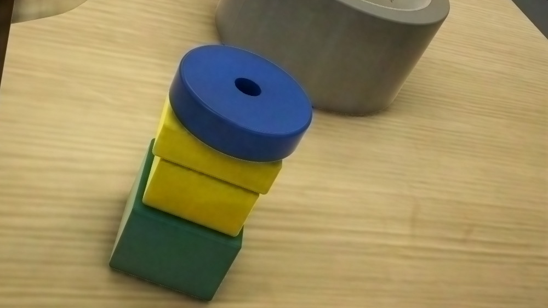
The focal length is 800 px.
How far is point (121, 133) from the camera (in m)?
0.28
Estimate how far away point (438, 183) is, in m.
0.33
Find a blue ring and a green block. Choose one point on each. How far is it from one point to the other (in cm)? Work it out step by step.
Blue ring: pixel (233, 100), depth ≈ 19.9 cm
Green block: pixel (136, 248), depth ≈ 22.3 cm
Offset across the image ≈ 4.7 cm
Depth offset = 22.3 - 19.9 = 2.4 cm
Distance = sqrt(offset across the image^2 + depth offset^2) = sqrt(4.7^2 + 2.4^2) = 5.3 cm
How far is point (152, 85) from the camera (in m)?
0.31
